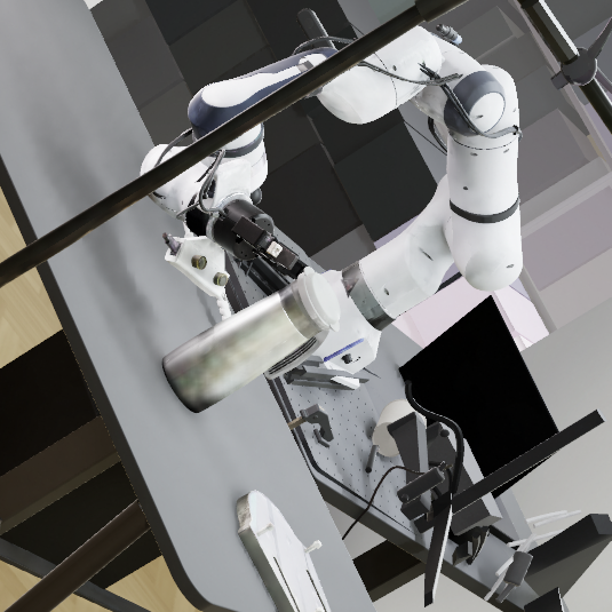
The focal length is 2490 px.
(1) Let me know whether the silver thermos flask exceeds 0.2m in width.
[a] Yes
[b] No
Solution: b
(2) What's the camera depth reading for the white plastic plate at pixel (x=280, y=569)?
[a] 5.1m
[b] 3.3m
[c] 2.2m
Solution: b
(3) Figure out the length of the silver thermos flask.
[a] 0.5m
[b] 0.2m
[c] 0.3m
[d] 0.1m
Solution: b
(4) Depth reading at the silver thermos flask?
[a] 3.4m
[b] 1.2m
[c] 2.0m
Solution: a
